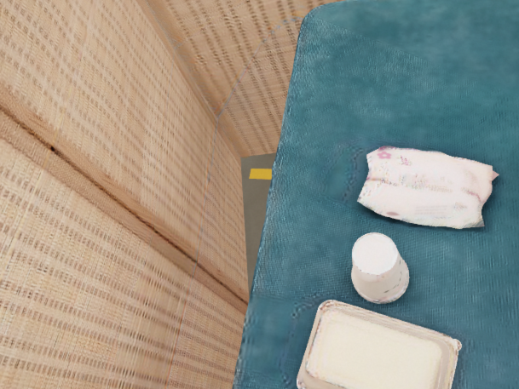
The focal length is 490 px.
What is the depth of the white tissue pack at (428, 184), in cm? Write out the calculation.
True span ~ 10.8 cm
Endpoints: (420, 224), (435, 150)
Apparent span = sqrt((435 - 420)**2 + (224 - 150)**2) = 76 px
Distance = focal length * true span / apparent span = 490 * 10.8 / 76 = 69.6 cm
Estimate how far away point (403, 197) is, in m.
0.65
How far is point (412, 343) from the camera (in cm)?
55.5
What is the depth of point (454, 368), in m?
0.58
